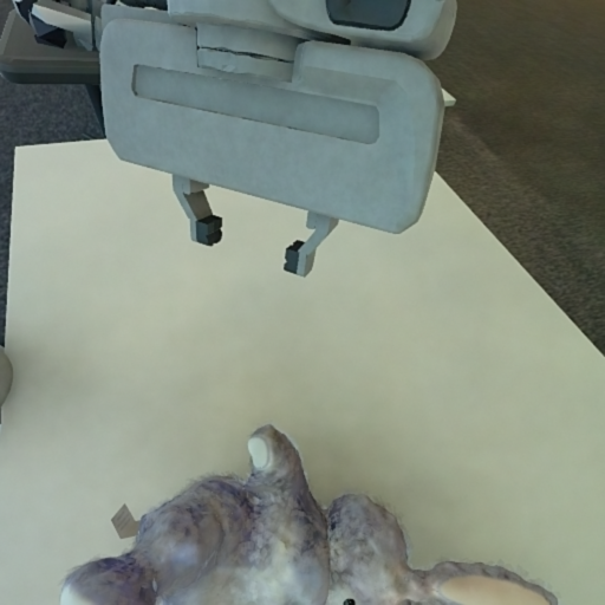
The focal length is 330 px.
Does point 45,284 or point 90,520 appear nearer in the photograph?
point 90,520

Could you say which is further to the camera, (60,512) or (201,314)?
(201,314)

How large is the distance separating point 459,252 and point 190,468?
55.0cm

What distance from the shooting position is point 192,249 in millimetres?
533

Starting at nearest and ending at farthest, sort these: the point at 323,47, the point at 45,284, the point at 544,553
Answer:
the point at 323,47
the point at 544,553
the point at 45,284

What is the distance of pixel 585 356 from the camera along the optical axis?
1.709 feet

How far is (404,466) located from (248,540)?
212 mm

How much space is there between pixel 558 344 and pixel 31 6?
1.75 metres

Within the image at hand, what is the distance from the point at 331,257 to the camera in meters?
0.56

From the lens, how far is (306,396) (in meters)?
0.43

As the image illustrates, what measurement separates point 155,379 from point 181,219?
28.3cm

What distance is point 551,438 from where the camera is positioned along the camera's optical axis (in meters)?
0.44

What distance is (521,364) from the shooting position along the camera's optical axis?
19.56 inches

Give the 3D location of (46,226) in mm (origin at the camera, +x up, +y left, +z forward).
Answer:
(118, 398, 520)

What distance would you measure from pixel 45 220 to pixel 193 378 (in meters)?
0.36

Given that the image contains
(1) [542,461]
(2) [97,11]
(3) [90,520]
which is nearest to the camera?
(3) [90,520]

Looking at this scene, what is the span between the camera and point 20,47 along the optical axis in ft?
3.66

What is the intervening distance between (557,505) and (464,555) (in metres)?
0.14

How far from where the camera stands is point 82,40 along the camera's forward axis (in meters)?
1.14

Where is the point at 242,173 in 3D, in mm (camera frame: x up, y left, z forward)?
(72, 33, 186)

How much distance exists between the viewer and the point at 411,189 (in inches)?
6.09

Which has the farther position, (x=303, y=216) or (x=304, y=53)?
(x=303, y=216)

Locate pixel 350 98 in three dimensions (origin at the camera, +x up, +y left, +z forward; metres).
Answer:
(0.091, -0.021, 0.150)
